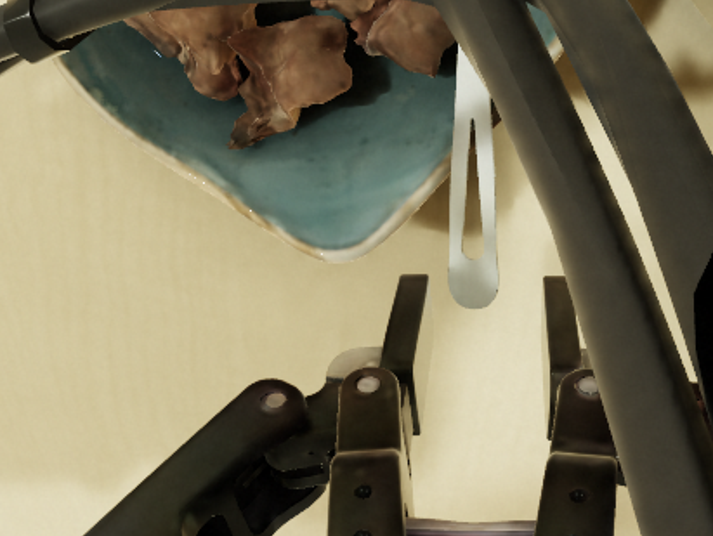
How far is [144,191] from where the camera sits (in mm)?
242

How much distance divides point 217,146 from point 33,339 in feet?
0.543

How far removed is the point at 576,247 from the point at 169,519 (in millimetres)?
103

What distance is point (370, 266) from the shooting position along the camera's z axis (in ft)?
0.775

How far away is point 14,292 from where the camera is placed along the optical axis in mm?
282

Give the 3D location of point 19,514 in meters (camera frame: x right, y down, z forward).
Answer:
(-0.223, 0.159, 0.376)

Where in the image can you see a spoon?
(481,280)

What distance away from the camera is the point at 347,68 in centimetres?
18.2

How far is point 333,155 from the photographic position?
0.623 ft

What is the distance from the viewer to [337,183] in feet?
0.610

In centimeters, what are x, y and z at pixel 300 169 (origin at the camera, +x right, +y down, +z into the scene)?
(-1.6, -2.8, 19.1)

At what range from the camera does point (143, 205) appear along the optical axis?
245 mm

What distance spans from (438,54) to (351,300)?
0.340 feet

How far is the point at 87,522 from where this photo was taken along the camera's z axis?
1.177 feet
